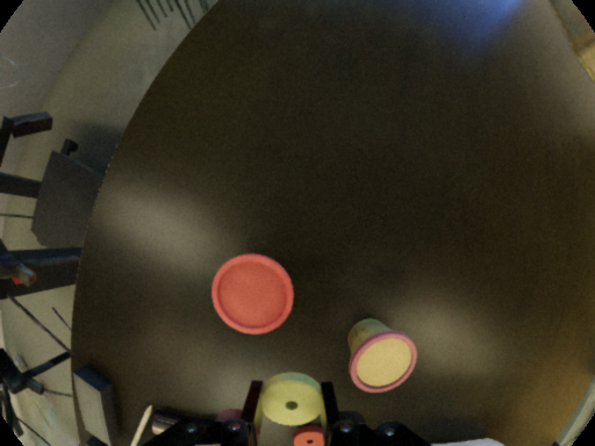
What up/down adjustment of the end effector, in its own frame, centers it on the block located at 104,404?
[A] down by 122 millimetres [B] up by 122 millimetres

A

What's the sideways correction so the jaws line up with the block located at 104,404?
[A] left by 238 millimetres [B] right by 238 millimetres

A

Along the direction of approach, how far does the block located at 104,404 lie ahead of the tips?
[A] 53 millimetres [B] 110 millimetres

A

